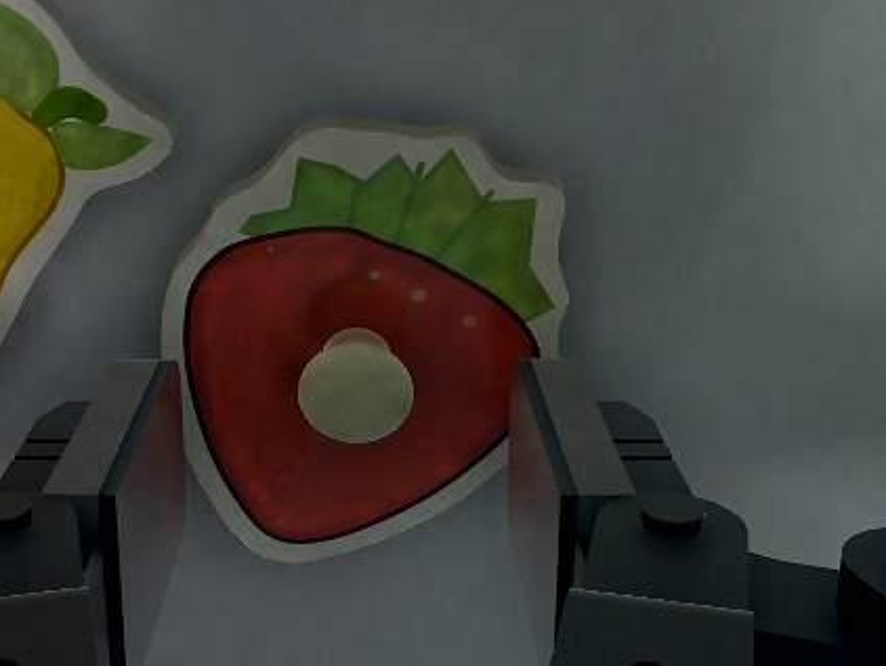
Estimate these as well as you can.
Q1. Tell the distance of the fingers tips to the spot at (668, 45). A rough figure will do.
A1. Around 2 inches.

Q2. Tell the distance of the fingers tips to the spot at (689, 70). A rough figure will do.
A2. Around 2 inches.

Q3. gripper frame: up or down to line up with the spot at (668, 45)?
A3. Up.

